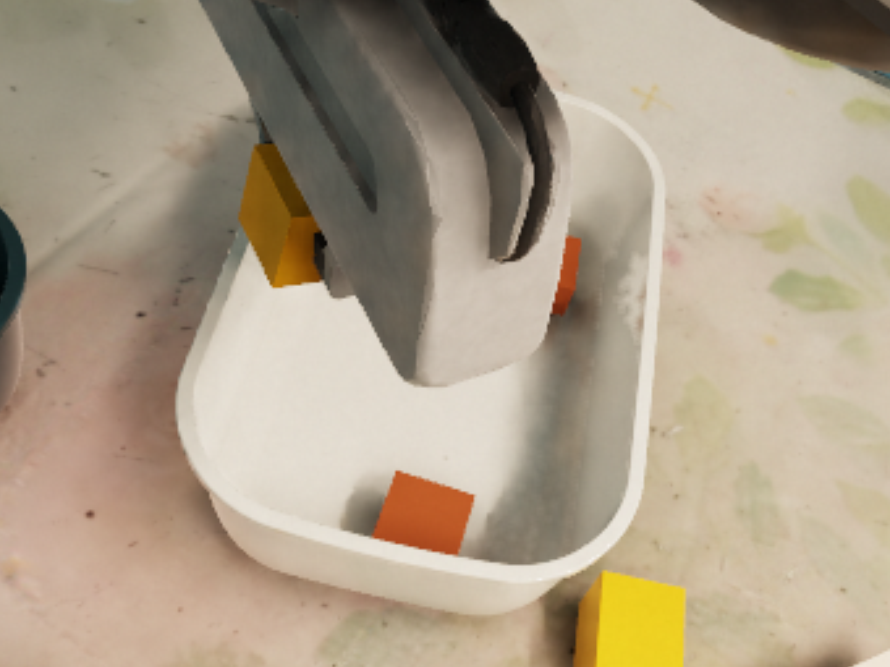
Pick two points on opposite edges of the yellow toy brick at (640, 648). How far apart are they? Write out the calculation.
Physical size ~ 4.0 cm
Edge pixels: (575, 642), (682, 652)
Apparent size = sqrt((682 - 575)**2 + (652 - 642)**2) = 107 px
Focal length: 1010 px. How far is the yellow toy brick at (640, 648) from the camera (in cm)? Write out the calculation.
Distance from the camera = focal length * physical size / apparent size = 1010 * 4.0 / 107 = 37.8 cm
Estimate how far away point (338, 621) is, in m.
0.371
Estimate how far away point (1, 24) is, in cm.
50.6
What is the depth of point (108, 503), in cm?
37.8
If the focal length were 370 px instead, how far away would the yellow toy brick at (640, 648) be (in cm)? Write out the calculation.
Distance from the camera = focal length * physical size / apparent size = 370 * 4.0 / 107 = 13.8 cm
